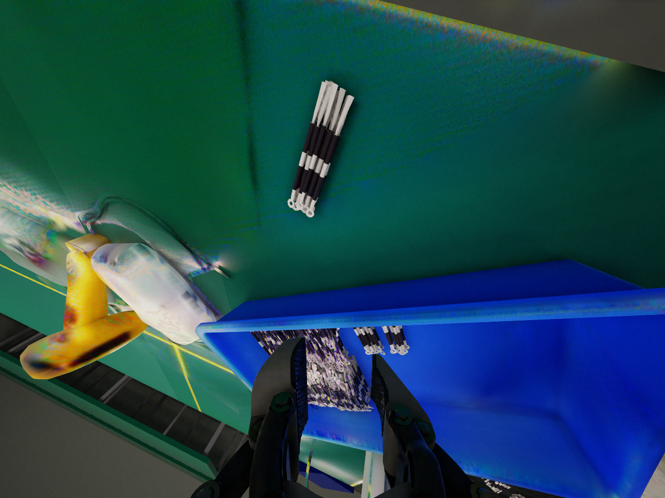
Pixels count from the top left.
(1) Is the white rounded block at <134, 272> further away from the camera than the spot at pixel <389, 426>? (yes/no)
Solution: Yes
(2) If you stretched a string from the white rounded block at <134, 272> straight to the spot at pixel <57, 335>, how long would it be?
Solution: The distance is about 0.192 metres.
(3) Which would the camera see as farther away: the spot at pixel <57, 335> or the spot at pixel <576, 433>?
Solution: That's the spot at pixel <57, 335>.
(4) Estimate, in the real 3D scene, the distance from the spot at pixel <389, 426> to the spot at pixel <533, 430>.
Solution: Around 0.330 metres.
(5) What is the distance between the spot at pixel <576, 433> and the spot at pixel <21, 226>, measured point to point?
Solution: I get 0.944 metres.
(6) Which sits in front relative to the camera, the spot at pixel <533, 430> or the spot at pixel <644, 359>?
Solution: The spot at pixel <644, 359> is nearer.
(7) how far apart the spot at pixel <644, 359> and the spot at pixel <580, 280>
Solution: ~0.064 metres
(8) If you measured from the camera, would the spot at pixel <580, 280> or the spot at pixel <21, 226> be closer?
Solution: The spot at pixel <580, 280> is closest.
